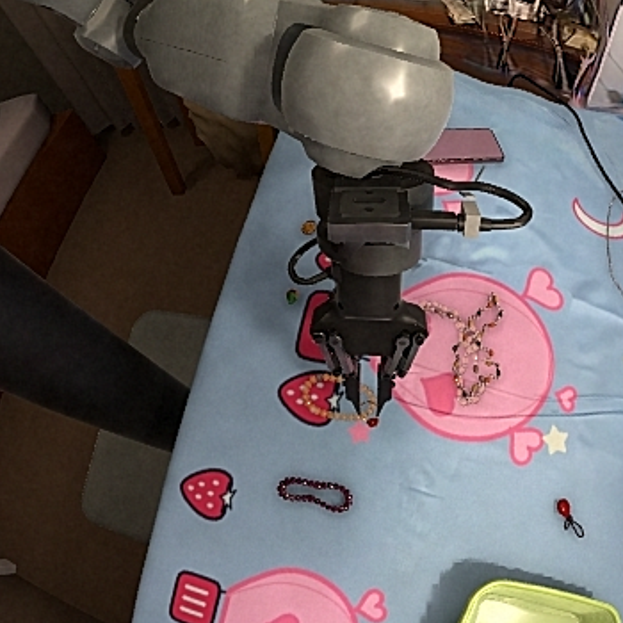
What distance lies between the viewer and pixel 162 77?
315mm

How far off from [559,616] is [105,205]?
191.3 cm

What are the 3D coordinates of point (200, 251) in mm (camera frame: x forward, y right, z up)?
(1482, -378, 212)

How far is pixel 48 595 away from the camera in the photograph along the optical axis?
1007mm

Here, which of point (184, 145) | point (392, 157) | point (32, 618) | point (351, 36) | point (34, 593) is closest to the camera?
point (351, 36)

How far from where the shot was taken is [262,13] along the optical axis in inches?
9.01

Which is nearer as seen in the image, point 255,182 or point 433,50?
point 433,50

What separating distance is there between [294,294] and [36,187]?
145.1cm

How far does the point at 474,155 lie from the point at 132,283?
1232 mm

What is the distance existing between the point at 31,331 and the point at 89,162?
168.3 cm

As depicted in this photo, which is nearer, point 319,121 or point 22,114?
point 319,121

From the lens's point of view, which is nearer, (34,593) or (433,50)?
(433,50)

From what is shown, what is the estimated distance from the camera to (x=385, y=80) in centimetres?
18.7

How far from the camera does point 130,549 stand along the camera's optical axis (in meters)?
1.07

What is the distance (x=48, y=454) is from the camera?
4.052ft

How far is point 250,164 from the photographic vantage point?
1489 mm

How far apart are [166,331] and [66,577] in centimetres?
86.8

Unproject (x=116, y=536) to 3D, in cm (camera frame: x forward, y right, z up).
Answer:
(109.1, -58.3, -65.1)

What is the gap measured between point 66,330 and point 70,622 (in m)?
1.06

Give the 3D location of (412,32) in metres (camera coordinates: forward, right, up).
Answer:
(0.185, 0.050, 0.139)

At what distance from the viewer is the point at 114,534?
1.09m

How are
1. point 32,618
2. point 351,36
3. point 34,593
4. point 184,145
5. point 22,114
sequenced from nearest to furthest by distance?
point 351,36 → point 32,618 → point 34,593 → point 22,114 → point 184,145

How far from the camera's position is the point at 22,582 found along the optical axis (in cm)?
101.0
